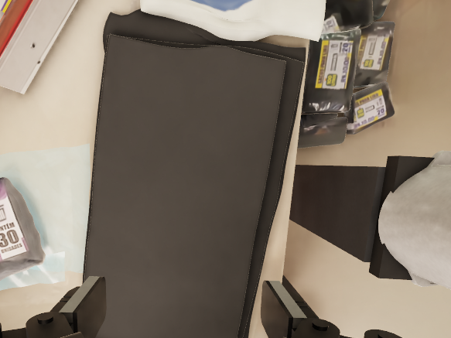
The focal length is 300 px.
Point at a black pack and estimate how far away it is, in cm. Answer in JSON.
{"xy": [328, 136], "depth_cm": 110.0}
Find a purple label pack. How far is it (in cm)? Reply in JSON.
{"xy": [19, 233], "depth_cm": 41.1}
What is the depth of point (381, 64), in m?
1.077
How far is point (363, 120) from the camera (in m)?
1.088
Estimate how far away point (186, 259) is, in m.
0.423
